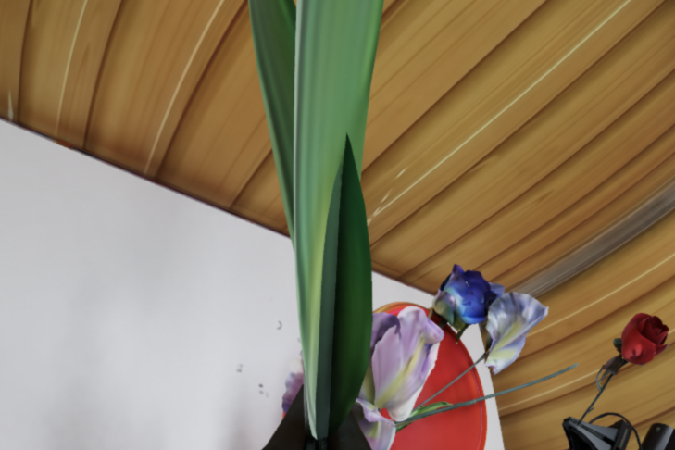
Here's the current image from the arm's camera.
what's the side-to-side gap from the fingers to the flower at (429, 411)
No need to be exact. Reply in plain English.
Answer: 11 centimetres right, approximately.
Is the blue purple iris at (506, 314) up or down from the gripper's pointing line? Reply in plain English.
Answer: Move the gripper down.
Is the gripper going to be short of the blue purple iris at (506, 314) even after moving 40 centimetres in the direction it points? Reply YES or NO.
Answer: NO
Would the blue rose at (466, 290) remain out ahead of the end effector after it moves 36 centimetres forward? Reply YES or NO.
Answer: NO
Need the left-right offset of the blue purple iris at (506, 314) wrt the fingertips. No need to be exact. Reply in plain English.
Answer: 19 centimetres right.
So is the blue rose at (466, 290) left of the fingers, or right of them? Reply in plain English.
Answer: I'm going with right.
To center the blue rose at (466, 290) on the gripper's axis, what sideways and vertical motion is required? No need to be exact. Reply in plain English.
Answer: Go 14 centimetres right and 9 centimetres down.
